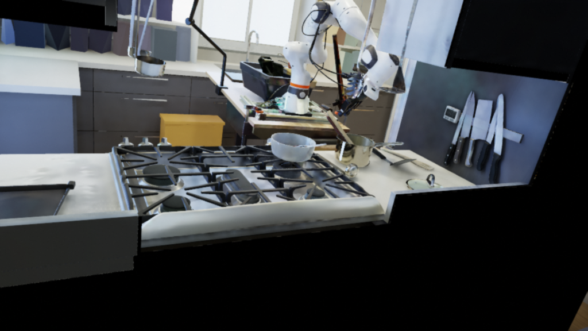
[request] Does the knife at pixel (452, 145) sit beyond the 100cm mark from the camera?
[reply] yes
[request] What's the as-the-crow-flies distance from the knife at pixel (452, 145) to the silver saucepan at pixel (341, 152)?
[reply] around 54cm
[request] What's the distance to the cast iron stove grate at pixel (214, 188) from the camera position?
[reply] around 129cm
